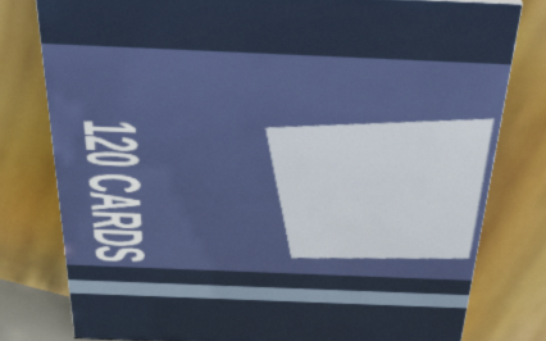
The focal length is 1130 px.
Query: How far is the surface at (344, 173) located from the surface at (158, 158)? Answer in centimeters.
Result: 3.3
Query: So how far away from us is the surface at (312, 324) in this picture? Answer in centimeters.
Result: 22.5
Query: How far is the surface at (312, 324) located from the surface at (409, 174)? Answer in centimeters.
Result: 4.2
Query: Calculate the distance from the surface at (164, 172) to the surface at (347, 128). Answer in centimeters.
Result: 3.4
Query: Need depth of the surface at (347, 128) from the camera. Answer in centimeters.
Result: 19.4
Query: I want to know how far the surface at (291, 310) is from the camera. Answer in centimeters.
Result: 22.3
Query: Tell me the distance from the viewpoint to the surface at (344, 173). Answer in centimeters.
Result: 20.1
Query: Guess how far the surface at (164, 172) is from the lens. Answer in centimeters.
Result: 20.2
